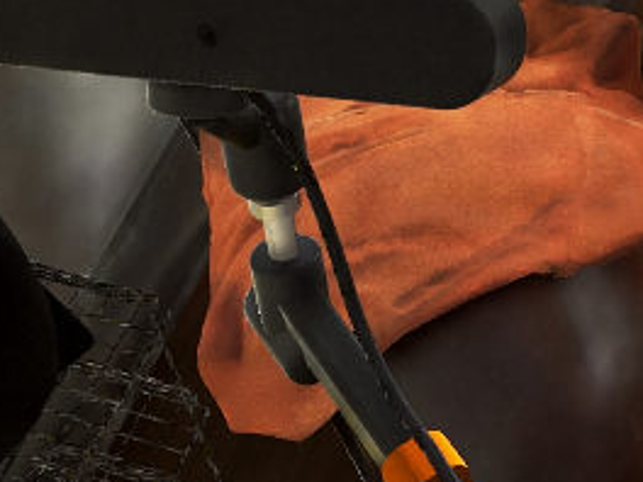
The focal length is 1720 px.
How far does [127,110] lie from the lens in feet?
6.143

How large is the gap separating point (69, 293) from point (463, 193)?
0.953 metres

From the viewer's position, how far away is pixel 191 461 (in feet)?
6.263

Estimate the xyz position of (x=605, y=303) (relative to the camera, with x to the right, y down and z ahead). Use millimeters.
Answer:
(157, 34, 946)

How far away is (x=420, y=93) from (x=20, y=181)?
1.320m

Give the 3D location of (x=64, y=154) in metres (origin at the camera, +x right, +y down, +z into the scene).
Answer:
(-0.262, -0.088, 1.771)

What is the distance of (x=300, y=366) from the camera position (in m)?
0.540

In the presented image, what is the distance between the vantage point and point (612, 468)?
2.917ft

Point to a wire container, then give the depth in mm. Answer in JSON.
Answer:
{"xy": [40, 271], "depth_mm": 1455}

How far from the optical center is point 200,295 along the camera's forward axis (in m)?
2.046

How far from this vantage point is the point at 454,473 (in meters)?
0.470

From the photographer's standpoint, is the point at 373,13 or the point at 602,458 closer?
the point at 373,13

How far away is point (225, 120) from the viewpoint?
1.554 feet

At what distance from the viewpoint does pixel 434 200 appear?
95.5cm

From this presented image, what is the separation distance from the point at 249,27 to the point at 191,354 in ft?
5.162

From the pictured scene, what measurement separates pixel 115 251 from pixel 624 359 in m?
1.041

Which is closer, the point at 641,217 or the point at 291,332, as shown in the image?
the point at 291,332
